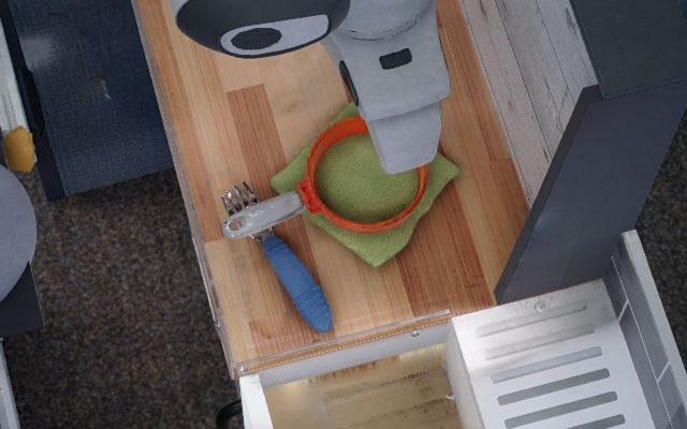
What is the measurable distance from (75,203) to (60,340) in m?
0.15

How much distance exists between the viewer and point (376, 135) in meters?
1.37

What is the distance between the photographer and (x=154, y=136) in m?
2.02

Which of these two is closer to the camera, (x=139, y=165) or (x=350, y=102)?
(x=350, y=102)

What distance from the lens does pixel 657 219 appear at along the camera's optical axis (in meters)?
2.09

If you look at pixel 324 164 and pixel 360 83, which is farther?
pixel 324 164

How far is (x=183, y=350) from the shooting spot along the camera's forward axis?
6.651 feet

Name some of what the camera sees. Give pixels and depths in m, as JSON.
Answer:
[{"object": "fork", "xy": [305, 296], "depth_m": 1.477}, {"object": "red pot", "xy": [306, 194], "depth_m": 1.484}]

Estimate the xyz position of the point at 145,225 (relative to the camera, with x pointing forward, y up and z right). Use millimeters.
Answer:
(2074, -12, -204)

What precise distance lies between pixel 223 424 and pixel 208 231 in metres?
0.28

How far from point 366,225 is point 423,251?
0.06m

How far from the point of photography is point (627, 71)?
1166 mm

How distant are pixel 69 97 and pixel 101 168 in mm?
164

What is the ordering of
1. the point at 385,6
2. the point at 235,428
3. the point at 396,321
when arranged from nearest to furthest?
the point at 385,6 < the point at 396,321 < the point at 235,428

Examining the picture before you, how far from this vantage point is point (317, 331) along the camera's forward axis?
148.3 cm

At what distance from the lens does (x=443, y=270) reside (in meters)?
1.50

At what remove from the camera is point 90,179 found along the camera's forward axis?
6.782 ft

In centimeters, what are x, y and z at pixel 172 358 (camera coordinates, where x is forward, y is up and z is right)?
(202.4, -14.5, -17.2)
